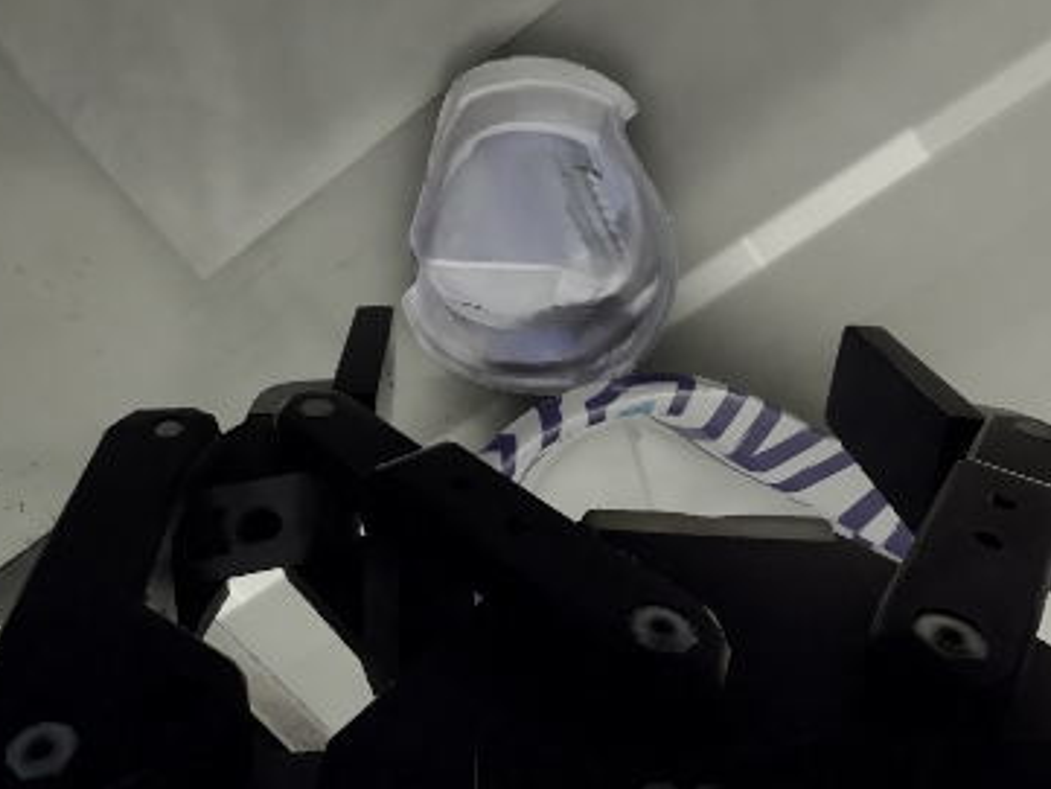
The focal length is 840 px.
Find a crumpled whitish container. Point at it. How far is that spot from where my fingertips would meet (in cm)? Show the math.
Where the fingertips would meet: pixel (603, 336), depth ≈ 17.4 cm
Crumpled whitish container: pixel (542, 117), depth ≈ 21.9 cm
Forward = object depth − fingertip depth = 21.9 − 17.4 = 4.5 cm
Right of the fingertips ≈ -0.8 cm
Down from the fingertips ≈ -5.4 cm
Straight-line distance = √(forward² + right² + down²) = √(4.5² + (-0.8)² + (-5.4)²) = 7.1 cm
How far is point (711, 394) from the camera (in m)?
0.207
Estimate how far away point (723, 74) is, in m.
0.217
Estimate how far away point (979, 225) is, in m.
0.225
